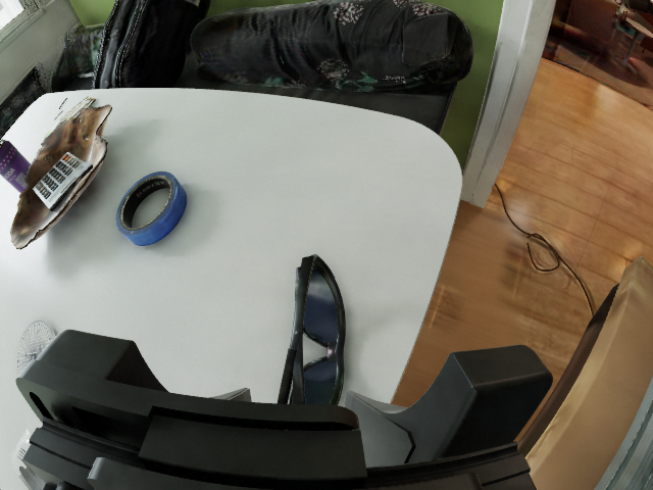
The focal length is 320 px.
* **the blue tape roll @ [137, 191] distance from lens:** 0.356 m.
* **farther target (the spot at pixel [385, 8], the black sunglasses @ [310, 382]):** The spot at pixel [385, 8].
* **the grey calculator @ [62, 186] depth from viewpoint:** 0.374 m.
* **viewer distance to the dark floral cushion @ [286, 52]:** 0.761 m.
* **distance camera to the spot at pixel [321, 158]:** 0.359 m.
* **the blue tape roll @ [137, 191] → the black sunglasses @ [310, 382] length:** 0.317 m.
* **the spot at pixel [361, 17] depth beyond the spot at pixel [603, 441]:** 0.469 m.
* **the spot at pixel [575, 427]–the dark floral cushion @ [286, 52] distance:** 0.955 m.
